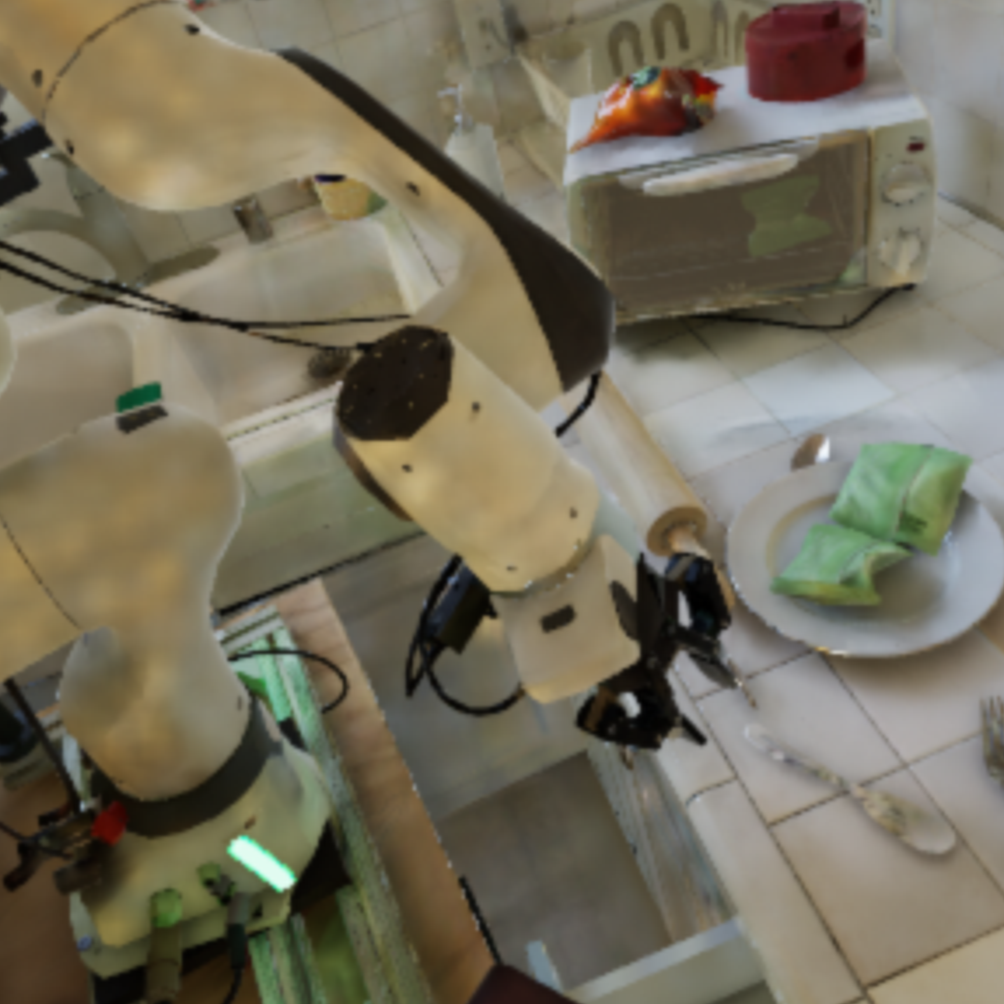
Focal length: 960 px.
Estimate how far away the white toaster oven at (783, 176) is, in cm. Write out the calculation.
Physical size ≈ 36.2 cm
Opposite edges: (563, 204), (936, 158)
Size in pixels = √((936 − 563)² + (204 − 158)²) = 376 px
Depth = focal length × physical size ÷ size in pixels = 960 × 36.2 ÷ 376 = 92.4 cm
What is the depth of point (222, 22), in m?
1.378
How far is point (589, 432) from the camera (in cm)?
91.8
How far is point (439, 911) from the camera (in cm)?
75.7
